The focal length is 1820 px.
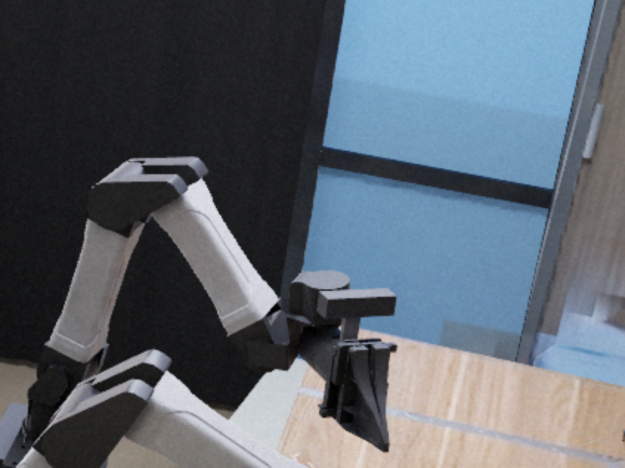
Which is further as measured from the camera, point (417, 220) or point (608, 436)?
point (417, 220)

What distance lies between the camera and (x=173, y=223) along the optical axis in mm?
2191

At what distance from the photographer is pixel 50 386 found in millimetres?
2323

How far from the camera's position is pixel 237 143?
392.6 cm

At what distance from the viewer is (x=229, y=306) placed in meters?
2.208

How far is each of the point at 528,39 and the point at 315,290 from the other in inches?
66.97

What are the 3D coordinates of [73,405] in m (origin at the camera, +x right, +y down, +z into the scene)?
(-0.232, 0.166, 1.769)

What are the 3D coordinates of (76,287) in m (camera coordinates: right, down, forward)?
(-0.295, 0.066, 2.277)

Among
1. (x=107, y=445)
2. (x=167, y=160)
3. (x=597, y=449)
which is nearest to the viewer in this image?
(x=107, y=445)

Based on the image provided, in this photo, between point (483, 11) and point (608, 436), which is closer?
point (608, 436)

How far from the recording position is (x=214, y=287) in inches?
86.98

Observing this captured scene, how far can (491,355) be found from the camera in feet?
13.251

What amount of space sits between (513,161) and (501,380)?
119.0cm

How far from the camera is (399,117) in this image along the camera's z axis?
151.18 inches

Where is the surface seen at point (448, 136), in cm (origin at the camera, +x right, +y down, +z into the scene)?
(28.8, -20.7, 384.3)

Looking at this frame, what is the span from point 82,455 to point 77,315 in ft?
1.822

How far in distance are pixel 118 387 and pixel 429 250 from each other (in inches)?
89.18

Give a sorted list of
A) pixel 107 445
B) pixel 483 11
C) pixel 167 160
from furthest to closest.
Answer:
pixel 483 11
pixel 167 160
pixel 107 445

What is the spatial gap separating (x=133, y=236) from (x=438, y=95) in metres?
1.662

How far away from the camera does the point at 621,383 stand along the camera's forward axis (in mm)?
3897

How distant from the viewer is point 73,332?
7.543 ft

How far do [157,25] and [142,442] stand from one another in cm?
217.6
